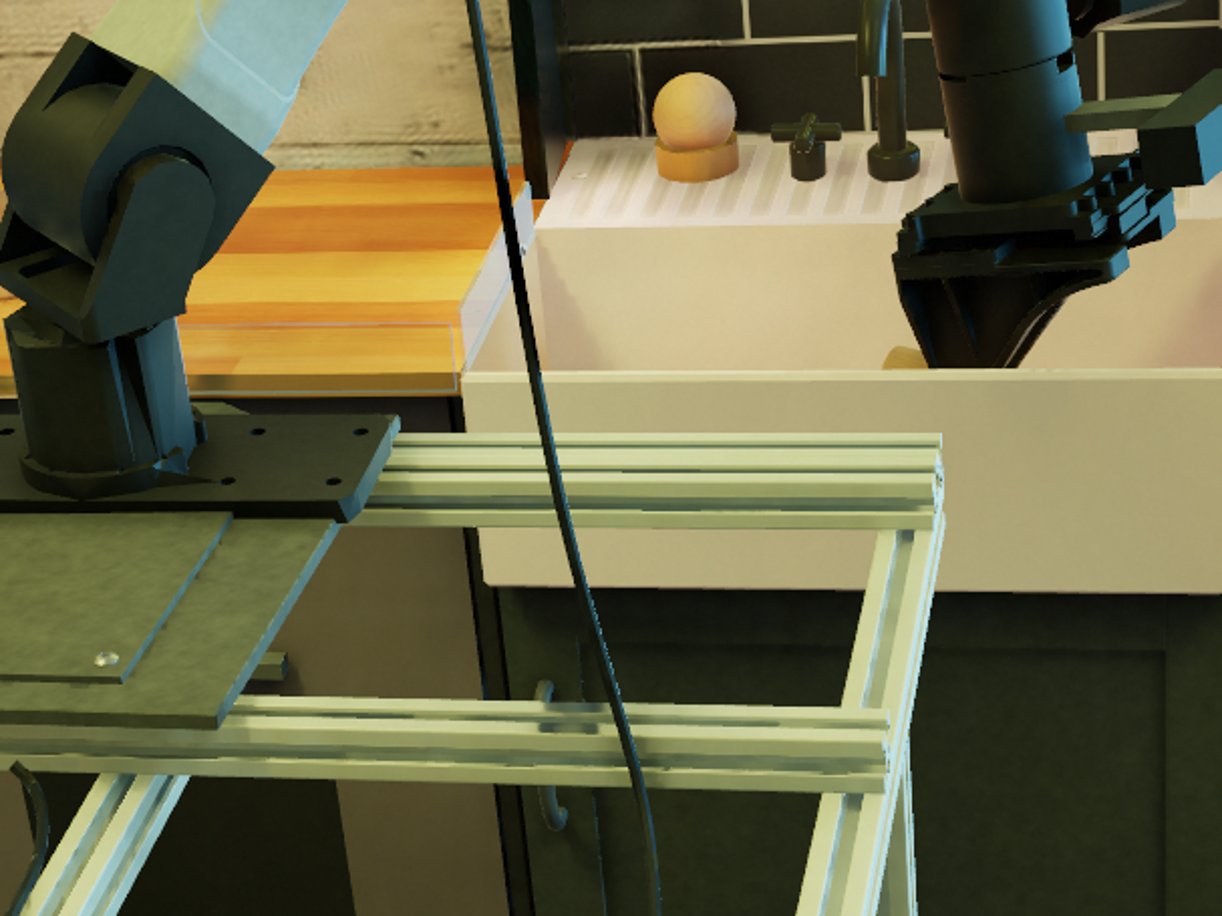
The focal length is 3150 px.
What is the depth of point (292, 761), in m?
1.024
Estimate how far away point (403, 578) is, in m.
1.472
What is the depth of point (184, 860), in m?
1.580
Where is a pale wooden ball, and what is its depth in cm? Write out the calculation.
Pixel: (685, 105)
Opposite edges: (654, 111), (734, 111)
Apparent size = 734 - 654 = 80 px
Real size ≈ 3.9 cm
Depth = focal length · real size / apparent size = 3150 · 3.9 / 80 = 153.6 cm
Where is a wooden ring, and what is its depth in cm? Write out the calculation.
Pixel: (703, 162)
Opposite edges: (656, 161), (738, 155)
Apparent size = √((738 - 656)² + (161 - 155)²) = 82 px
Real size ≈ 4.1 cm
Depth = focal length · real size / apparent size = 3150 · 4.1 / 82 = 157.5 cm
